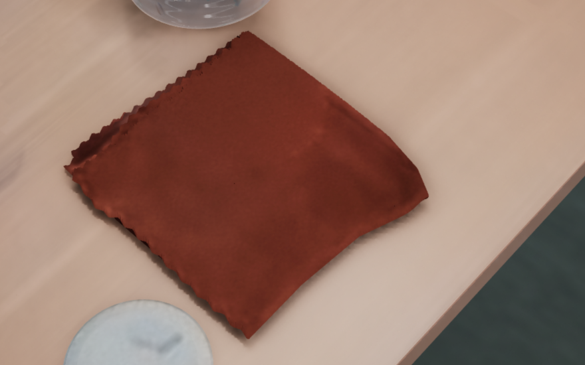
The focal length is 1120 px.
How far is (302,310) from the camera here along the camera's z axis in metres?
0.60

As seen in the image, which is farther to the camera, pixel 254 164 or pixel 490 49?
pixel 490 49

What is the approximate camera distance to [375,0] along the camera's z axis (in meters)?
0.72

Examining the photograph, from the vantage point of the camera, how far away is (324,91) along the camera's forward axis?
66.6 centimetres

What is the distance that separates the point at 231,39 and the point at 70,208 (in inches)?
5.97

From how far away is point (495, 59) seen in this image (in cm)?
69.0

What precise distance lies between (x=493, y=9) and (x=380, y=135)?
0.13m

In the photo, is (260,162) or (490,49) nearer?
(260,162)

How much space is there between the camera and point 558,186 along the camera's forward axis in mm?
639

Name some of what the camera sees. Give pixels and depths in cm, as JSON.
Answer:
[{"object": "brown cloth", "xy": [277, 156], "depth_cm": 64.4}]

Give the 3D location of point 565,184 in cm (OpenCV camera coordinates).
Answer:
(15.6, 0.1, 64.2)

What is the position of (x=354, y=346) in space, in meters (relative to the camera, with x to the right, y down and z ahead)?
(0.033, 0.086, 0.588)

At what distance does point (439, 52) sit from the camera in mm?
693

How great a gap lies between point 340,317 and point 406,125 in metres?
0.13

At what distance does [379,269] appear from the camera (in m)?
0.61

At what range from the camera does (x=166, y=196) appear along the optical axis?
0.63 m

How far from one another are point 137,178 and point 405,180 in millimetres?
152

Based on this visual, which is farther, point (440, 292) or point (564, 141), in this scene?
point (564, 141)
